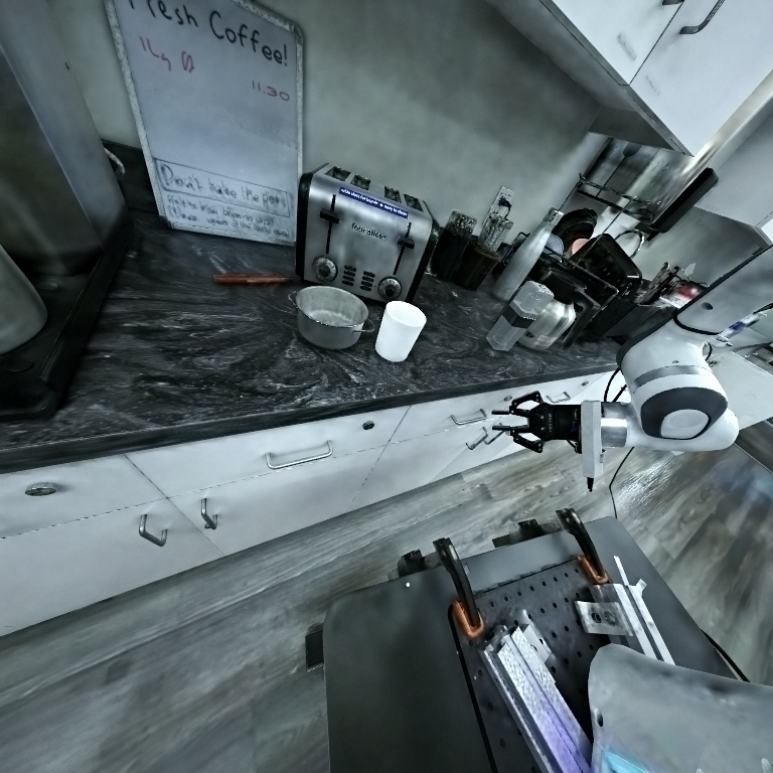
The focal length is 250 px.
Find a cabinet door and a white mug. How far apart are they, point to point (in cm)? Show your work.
Cabinet door: at (275, 505), depth ≈ 60.2 cm
White mug: at (402, 325), depth ≈ 39.0 cm
Gap across the image ≈ 49.0 cm
Depth gap = 60.2 - 39.0 = 21.2 cm
Straight-line distance = sqrt(gap across the image^2 + depth gap^2) = sqrt(49.0^2 + 21.2^2) = 53.4 cm
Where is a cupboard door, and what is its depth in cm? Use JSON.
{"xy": [405, 455], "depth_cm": 68.8}
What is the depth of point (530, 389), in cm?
66.6
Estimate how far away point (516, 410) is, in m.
0.552
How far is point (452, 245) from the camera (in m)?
0.724
